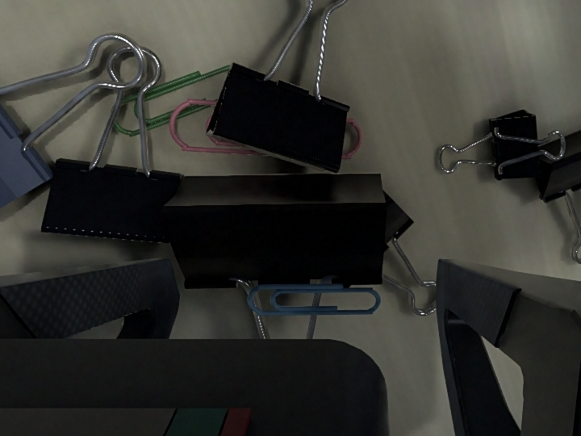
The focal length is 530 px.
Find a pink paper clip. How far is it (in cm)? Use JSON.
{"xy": [219, 150], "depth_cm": 13.8}
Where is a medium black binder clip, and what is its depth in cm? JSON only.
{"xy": [136, 199], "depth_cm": 12.9}
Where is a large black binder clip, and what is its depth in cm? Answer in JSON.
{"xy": [199, 218], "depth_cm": 12.0}
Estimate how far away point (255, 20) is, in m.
0.136
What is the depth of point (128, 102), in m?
0.131
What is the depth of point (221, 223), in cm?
12.1
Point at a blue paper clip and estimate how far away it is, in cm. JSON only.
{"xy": [310, 288], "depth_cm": 13.5}
